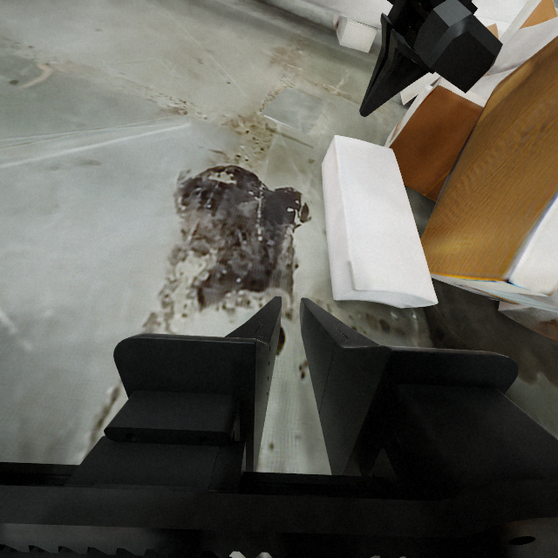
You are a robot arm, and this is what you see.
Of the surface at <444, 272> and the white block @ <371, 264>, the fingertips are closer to the white block @ <371, 264>.
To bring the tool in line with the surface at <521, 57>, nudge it right.
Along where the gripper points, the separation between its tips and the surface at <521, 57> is 22.0 cm.
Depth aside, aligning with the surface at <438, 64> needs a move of 12.3 cm right and 16.7 cm up.
